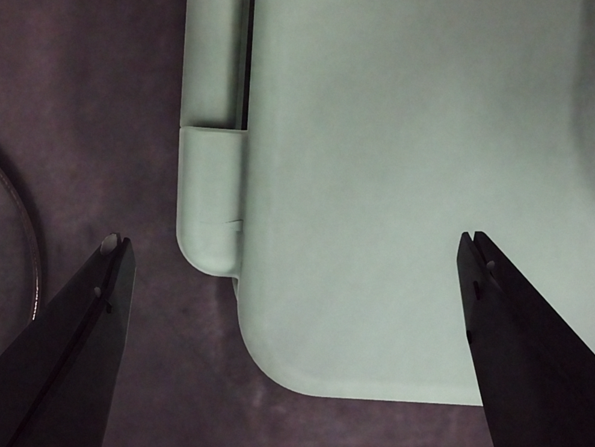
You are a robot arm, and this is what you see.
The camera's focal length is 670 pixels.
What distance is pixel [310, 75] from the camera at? 20.9 cm
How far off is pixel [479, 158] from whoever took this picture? 21.1 cm
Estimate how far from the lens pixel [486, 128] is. 21.0 cm
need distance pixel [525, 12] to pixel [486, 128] 3.7 cm
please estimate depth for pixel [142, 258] 30.4 cm
